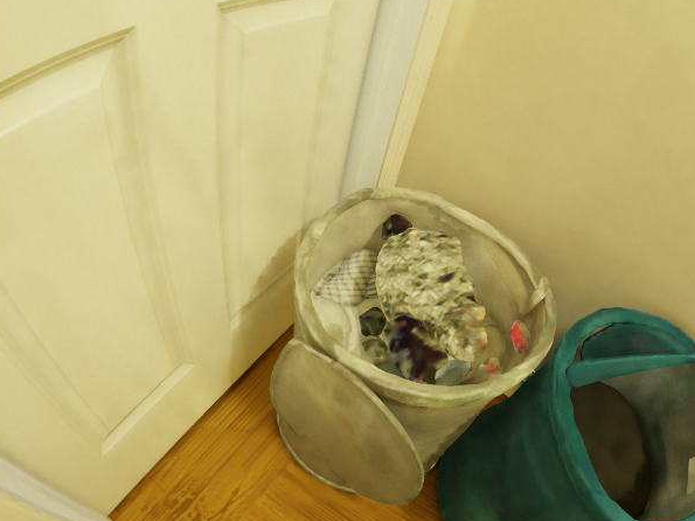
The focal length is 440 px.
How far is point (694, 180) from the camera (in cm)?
54.6
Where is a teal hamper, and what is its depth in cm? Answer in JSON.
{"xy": [525, 512], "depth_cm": 63.2}
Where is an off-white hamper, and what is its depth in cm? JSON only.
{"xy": [394, 432], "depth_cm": 57.2}
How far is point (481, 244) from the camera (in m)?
0.83
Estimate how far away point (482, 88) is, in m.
0.68
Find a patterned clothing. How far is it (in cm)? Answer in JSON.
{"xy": [405, 259], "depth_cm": 76.4}
